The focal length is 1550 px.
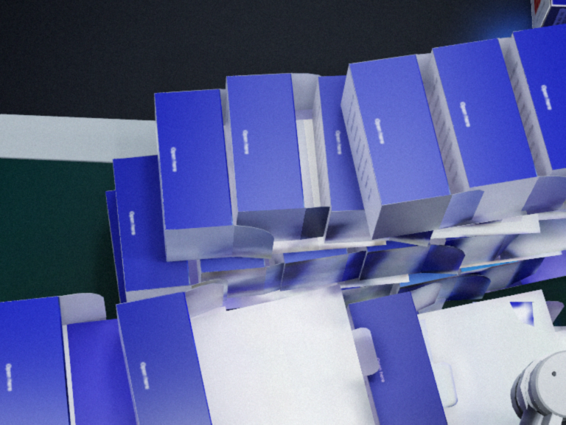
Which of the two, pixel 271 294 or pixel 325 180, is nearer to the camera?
pixel 325 180

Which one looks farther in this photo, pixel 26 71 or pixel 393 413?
pixel 26 71

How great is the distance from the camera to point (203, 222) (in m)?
1.255

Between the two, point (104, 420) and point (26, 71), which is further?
point (26, 71)

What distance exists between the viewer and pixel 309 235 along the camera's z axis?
132.5cm

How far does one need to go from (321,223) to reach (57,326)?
24.1 cm

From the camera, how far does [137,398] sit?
3.923 ft

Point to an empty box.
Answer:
(250, 282)

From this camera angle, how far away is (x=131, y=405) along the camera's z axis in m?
1.267

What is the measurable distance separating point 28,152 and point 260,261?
308 mm

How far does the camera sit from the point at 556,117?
122.3cm

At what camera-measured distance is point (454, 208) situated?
122.7 cm

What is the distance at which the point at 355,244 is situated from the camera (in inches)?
52.45

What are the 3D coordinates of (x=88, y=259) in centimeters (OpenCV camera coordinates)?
(-18.4, 4.4, 147.1)

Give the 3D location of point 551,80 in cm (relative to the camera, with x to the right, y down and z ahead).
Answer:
(21.4, -10.5, 123.6)

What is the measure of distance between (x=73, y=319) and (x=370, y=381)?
25.1cm

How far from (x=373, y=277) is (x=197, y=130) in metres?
0.226

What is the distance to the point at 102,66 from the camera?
5.099 feet
